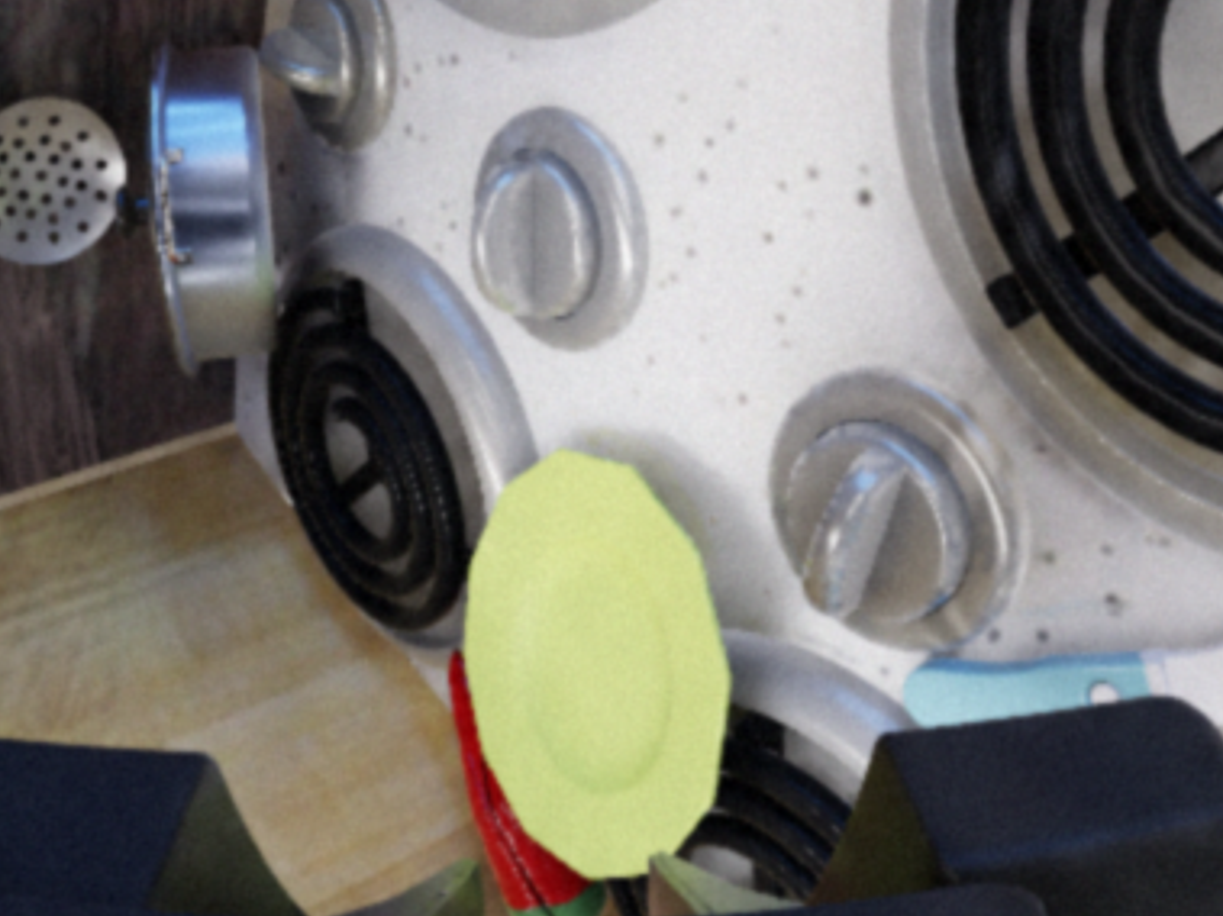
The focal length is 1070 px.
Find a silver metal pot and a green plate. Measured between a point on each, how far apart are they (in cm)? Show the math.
Silver metal pot: pixel (204, 227), depth ≈ 24.8 cm
Green plate: pixel (588, 624), depth ≈ 24.0 cm
Gap across the image ≈ 13.2 cm
Depth gap = 24.8 - 24.0 = 0.8 cm
Straight-line distance = √(gap across the image² + depth gap²) = √(13.2² + 0.8²) = 13.2 cm
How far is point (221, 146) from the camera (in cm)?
24.8
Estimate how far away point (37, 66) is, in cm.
27.3
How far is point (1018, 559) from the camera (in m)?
0.164
